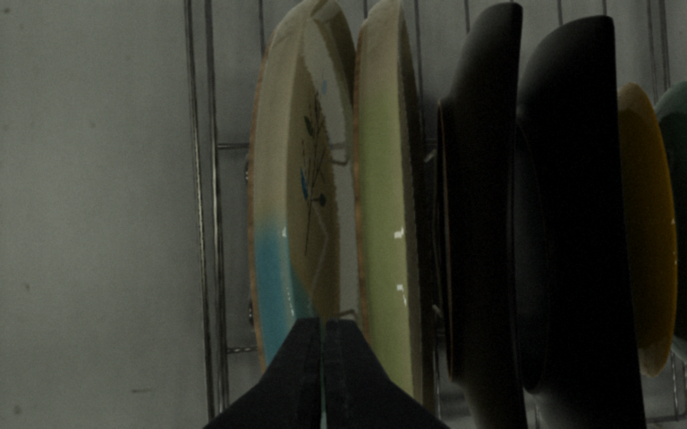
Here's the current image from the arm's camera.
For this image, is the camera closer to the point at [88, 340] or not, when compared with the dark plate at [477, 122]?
nope
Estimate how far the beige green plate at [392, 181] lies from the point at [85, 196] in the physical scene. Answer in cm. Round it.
24 centimetres
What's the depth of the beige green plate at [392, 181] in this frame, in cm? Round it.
23 centimetres
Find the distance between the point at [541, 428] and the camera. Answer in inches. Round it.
18 inches
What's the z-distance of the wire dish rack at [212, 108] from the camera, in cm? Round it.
38 centimetres
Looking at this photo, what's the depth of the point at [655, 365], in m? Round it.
0.36 metres
